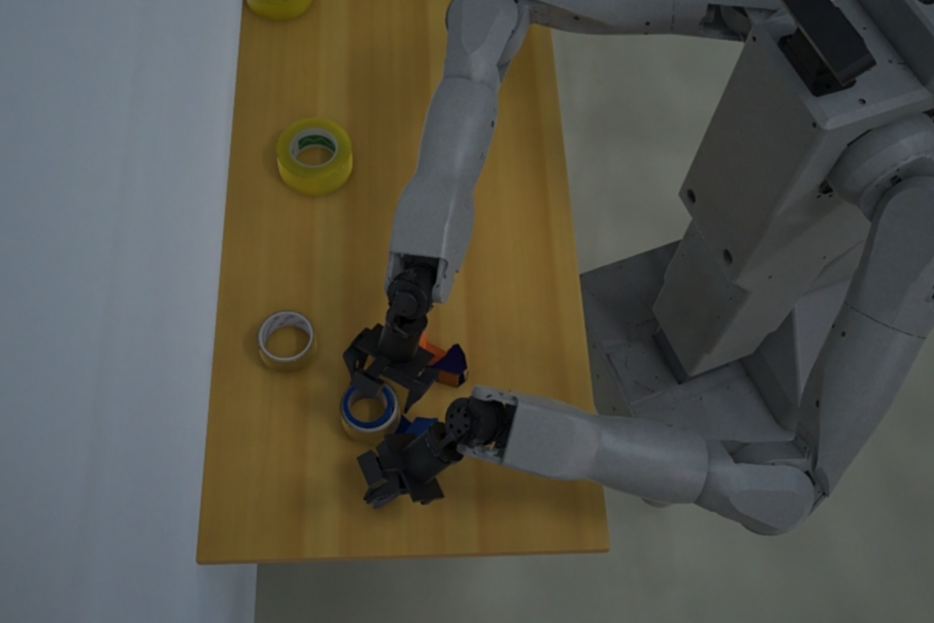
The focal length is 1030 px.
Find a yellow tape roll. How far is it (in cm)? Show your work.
Location: (314, 179)
Edges: (314, 117), (314, 194)
Apparent size = 194 - 117 = 77 px
Real size ≈ 13.9 cm
Depth = focal length * real size / apparent size = 1030 * 13.9 / 77 = 185.9 cm
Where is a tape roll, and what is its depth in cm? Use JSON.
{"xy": [368, 433], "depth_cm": 154.3}
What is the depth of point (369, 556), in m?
1.500
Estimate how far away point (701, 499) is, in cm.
140.9
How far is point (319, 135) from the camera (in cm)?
182.5
